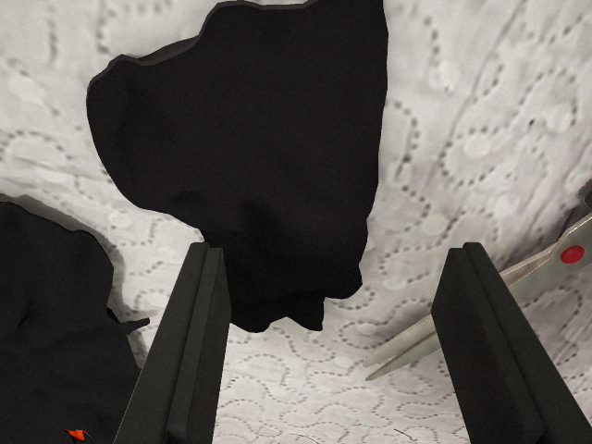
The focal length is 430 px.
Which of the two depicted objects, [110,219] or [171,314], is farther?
[110,219]

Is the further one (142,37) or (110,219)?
(110,219)

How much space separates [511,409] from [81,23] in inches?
4.91

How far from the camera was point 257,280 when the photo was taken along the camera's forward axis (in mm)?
157

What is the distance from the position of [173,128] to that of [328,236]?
0.186 feet

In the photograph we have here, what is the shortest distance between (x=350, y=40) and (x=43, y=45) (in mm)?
79

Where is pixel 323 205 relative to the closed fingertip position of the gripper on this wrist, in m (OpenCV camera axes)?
(-0.001, -0.019, 0.027)

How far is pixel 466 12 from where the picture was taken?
0.111 metres

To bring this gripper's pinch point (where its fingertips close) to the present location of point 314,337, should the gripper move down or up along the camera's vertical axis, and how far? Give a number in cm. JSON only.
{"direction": "down", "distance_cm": 3.9}

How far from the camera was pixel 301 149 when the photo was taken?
0.115 meters

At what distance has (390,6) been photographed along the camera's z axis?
10.8 centimetres

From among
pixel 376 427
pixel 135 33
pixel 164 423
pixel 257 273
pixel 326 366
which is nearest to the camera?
pixel 164 423

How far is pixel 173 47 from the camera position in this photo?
0.106m

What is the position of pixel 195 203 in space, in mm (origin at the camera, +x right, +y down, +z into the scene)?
(-32, -6, 136)

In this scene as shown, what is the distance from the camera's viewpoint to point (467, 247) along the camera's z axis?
3.73 inches

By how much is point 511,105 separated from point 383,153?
0.040 metres

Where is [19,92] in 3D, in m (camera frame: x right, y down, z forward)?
(-0.077, -0.036, 0.121)

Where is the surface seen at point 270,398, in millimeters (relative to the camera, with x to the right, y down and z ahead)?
(-14, 97, 237)

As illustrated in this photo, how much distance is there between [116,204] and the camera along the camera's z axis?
0.154 metres

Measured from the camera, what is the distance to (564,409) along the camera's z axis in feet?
0.216

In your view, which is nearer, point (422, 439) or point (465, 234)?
point (465, 234)

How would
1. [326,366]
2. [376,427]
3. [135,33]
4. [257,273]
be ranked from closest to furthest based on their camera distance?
[135,33] < [257,273] < [326,366] < [376,427]

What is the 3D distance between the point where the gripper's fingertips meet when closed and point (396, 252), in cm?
6.0

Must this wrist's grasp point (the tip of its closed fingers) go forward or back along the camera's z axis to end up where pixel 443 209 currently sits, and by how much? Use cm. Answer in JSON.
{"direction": "forward", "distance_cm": 4.2}

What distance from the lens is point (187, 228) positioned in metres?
0.161

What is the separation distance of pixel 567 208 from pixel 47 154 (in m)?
0.178

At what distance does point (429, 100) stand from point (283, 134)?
0.044 meters
